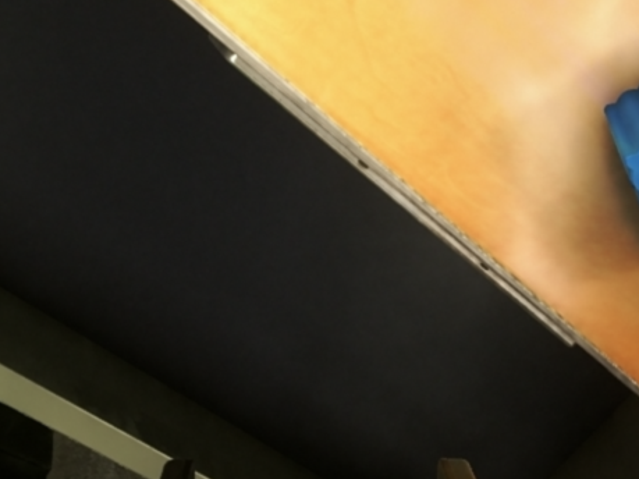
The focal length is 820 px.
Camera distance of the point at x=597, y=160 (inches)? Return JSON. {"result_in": 9.6}
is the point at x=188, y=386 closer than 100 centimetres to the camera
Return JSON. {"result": true}
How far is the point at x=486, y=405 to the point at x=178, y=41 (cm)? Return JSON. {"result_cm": 30.9}
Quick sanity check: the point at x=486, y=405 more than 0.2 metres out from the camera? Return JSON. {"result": true}
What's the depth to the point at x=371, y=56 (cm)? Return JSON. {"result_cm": 21.2}
